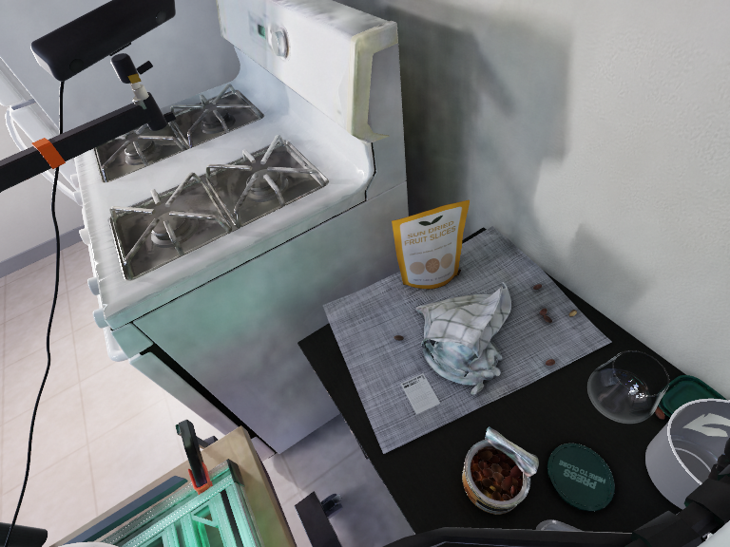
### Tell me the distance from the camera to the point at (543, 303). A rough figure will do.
75 centimetres.

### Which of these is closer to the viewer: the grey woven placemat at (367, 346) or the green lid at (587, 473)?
Pretty sure it's the green lid.

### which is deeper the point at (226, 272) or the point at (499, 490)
It would be the point at (226, 272).

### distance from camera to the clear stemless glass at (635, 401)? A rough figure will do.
About 53 centimetres.

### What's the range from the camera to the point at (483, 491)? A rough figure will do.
About 52 centimetres from the camera.

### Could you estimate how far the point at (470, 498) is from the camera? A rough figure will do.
Its depth is about 55 centimetres.

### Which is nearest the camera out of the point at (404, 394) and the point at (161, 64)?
The point at (404, 394) is the nearer one.

